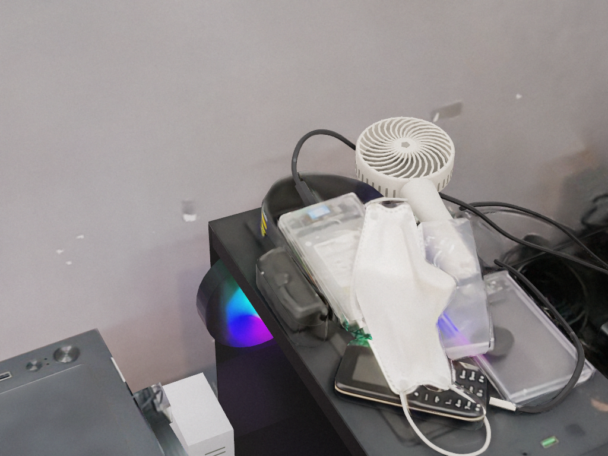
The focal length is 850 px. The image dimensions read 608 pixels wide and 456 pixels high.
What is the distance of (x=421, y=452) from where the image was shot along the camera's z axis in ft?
2.037

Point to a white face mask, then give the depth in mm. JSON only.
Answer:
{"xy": [404, 324], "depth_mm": 682}

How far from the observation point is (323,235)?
76.5cm

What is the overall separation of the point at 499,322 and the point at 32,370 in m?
0.382

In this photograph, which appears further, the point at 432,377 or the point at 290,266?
the point at 290,266

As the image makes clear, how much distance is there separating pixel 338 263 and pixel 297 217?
76mm

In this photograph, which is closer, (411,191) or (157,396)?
(157,396)

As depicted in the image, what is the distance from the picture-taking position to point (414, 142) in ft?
2.917

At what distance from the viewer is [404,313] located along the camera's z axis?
2.262 ft

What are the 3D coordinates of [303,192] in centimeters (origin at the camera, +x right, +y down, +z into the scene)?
(0.0, -3.4, 81.7)

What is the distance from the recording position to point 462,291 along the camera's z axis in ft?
2.409

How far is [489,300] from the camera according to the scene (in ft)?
2.428

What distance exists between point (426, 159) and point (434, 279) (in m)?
0.195

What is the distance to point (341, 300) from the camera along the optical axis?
2.284 feet

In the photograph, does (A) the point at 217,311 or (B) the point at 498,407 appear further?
(A) the point at 217,311

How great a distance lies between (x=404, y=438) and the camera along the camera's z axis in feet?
2.070

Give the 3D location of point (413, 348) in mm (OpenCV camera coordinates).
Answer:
(87, 95, 671)

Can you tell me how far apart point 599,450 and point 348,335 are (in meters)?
0.215
